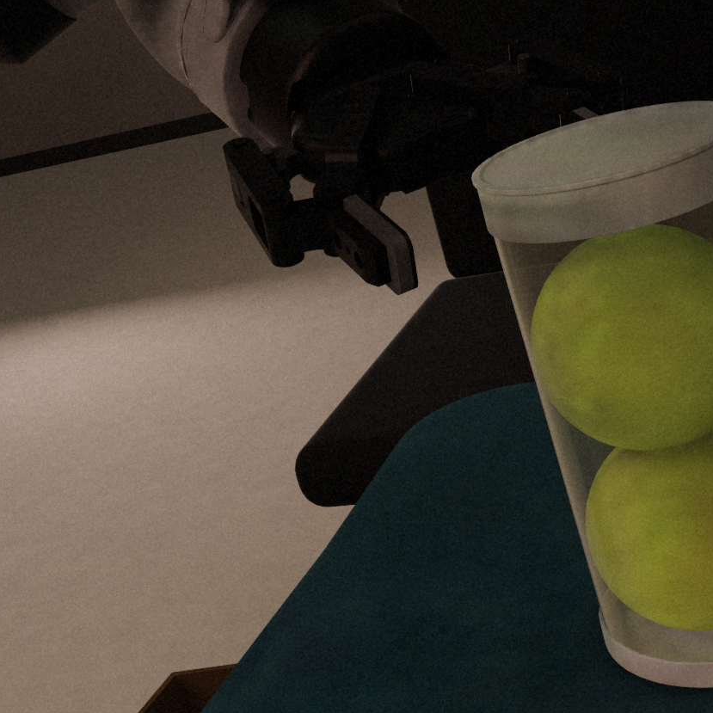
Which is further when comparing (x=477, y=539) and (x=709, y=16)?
(x=709, y=16)

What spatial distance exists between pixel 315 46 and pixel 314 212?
3.40 inches

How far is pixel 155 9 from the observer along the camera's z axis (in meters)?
0.663

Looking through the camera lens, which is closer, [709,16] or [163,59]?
[163,59]

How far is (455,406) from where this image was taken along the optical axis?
711mm

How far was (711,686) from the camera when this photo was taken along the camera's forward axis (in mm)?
440

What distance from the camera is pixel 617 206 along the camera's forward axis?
38.4 cm

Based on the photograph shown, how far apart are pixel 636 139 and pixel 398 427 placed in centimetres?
82.3

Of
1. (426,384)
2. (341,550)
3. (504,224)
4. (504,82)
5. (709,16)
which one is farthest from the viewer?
(709,16)

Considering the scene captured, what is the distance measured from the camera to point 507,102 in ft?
1.777

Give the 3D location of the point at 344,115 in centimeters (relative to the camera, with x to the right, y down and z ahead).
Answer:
(-0.4, -8.9, 54.0)

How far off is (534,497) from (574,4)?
0.949m

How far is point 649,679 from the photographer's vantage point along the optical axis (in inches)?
17.80

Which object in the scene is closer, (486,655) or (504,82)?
(486,655)

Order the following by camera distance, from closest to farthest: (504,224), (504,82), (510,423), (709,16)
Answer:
(504,224)
(504,82)
(510,423)
(709,16)

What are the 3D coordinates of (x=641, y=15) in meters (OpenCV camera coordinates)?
(0.276, -0.331, 1.424)

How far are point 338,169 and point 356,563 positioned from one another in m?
0.162

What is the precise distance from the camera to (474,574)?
0.548 metres

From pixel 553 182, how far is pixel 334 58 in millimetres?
192

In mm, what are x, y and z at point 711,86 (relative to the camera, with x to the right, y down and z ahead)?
(345, -262, 1428)

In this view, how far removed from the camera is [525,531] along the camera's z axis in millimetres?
569

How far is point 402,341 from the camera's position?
1434 millimetres
